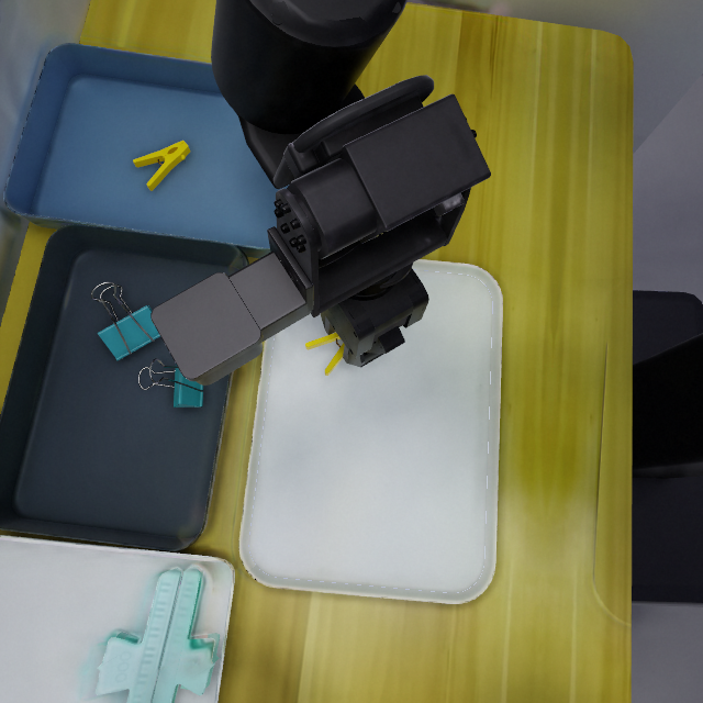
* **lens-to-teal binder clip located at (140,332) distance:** 55.5 cm
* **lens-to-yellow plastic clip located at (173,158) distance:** 60.0 cm
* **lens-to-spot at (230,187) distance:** 60.6 cm
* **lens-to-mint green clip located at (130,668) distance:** 48.1 cm
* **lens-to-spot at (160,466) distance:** 53.7 cm
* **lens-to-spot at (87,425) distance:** 54.4 cm
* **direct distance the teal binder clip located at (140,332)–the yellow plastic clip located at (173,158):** 18.1 cm
